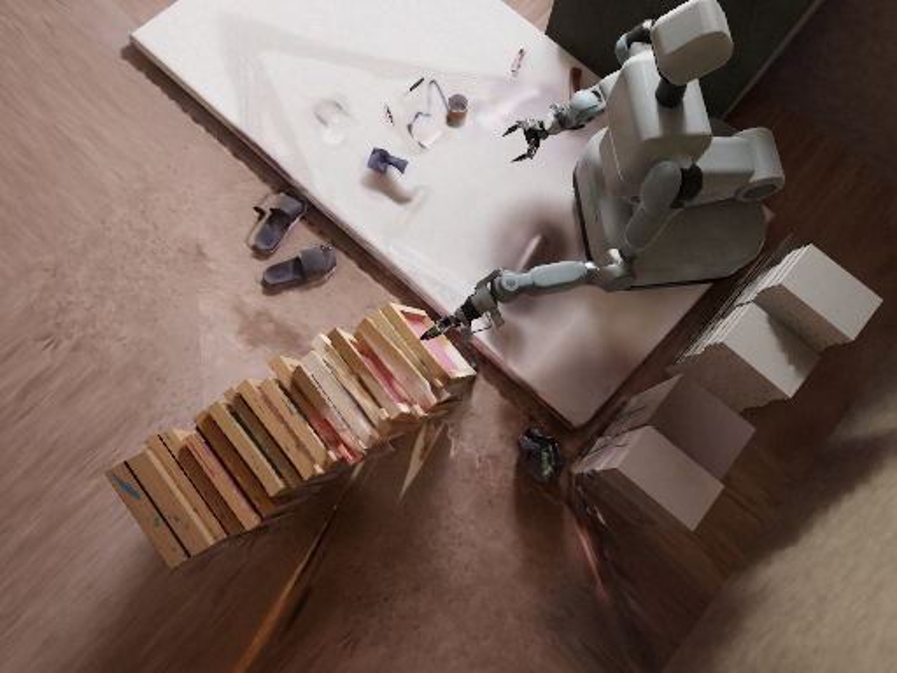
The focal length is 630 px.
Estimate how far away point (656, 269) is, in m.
2.129
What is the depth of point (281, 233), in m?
2.387
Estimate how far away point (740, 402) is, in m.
2.134
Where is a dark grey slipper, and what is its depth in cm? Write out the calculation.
Location: (317, 267)
Opposite edges: (263, 273), (336, 257)
Size in the image = sqrt((336 - 263)^2 + (273 - 257)^2) = 75 px
Physical size ≈ 27.5 cm
Distance from the camera = focal length * physical size / size in the image = 630 * 27.5 / 75 = 231.0 cm
